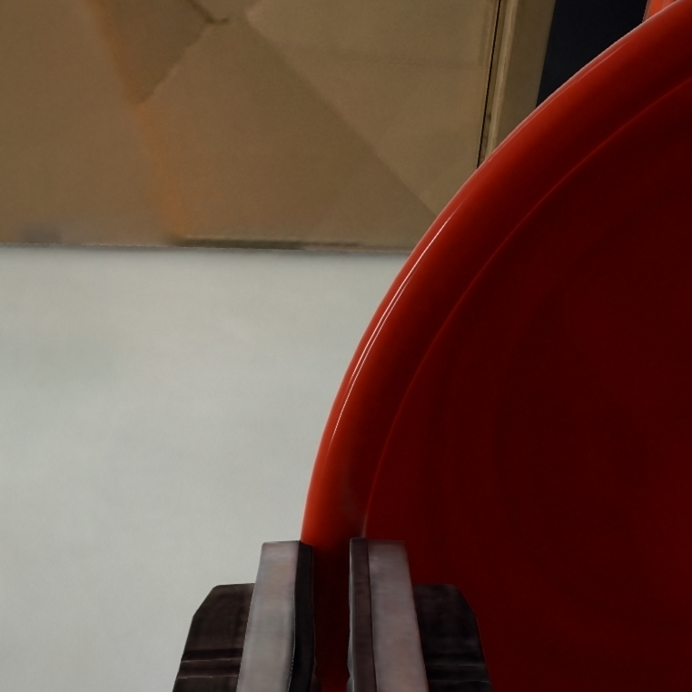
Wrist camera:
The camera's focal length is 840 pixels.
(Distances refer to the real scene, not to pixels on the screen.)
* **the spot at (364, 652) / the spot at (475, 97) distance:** 86.8 cm
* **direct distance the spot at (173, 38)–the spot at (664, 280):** 80.5 cm
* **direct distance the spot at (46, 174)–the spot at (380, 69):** 40.0 cm
